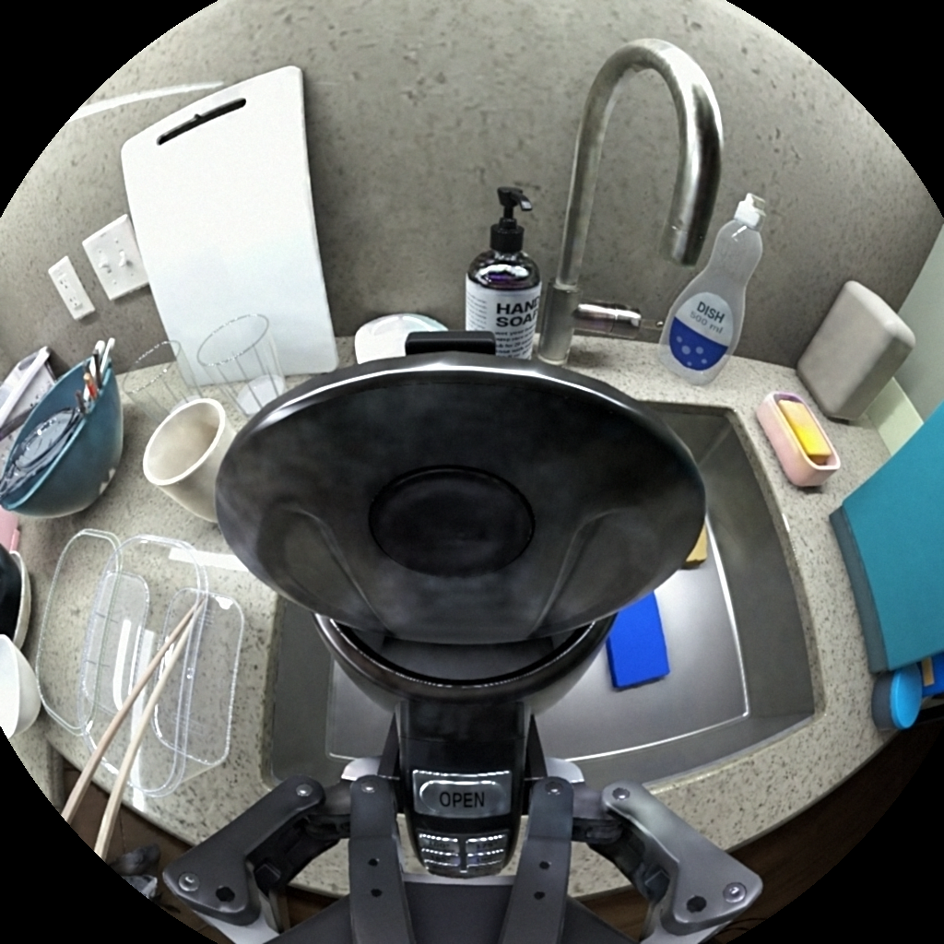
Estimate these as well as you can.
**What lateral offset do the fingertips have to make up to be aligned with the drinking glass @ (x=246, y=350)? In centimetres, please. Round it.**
left: 22

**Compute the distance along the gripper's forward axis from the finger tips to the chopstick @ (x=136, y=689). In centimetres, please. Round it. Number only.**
4

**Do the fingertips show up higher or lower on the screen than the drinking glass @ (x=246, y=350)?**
lower

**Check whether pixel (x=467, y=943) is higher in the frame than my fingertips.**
no

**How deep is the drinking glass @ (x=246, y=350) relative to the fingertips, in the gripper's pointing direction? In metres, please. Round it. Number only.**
0.19

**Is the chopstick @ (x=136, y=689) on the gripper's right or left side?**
left

